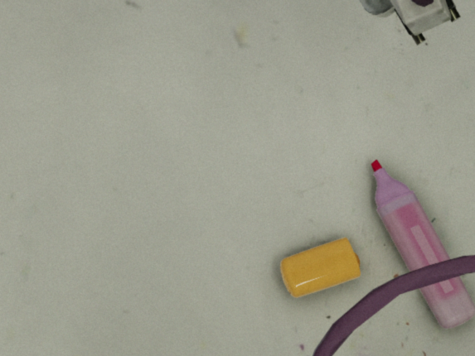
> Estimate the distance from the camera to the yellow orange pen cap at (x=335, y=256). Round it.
About 1.3 m from the camera.
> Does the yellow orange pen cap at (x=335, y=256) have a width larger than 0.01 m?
Yes.
